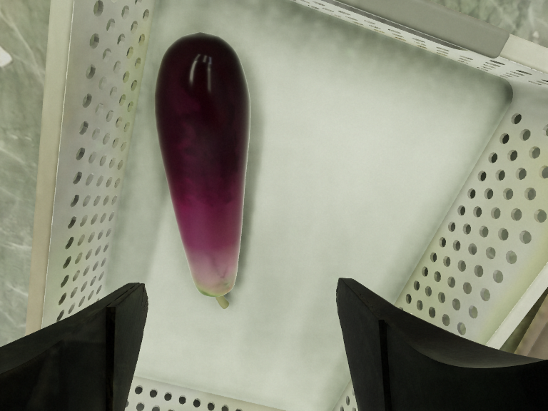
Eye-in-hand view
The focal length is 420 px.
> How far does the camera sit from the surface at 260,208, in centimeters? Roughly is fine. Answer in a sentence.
The depth is 25cm.
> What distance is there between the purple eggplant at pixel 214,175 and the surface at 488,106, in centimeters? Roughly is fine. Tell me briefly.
Roughly 15cm in a straight line.
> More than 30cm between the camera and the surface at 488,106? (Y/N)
N.
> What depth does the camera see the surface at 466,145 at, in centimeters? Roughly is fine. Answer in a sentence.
I'd say 23cm.
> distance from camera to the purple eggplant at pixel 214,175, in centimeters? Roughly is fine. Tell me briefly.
20cm or so.
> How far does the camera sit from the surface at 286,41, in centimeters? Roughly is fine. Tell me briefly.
21cm from the camera.
